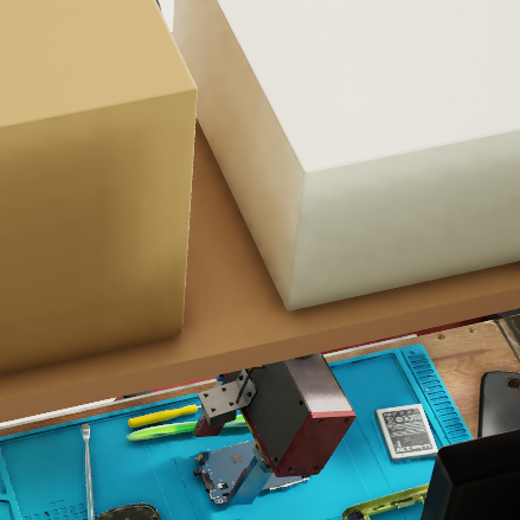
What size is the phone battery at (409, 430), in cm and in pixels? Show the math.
Physical span ≈ 4.5 cm
Endpoints: (383, 440), (428, 424)
Span in the image = √((428 - 383)² + (440 - 424)²) = 48 px
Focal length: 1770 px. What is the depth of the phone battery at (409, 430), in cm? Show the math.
Depth = focal length × physical span / span in the image = 1770 × 4.5 / 48 = 165.9 cm
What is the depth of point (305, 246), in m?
0.79
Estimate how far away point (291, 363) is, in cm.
142.3
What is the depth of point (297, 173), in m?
0.76
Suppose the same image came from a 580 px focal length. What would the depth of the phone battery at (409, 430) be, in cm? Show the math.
Depth = focal length × physical span / span in the image = 580 × 4.5 / 48 = 54.4 cm
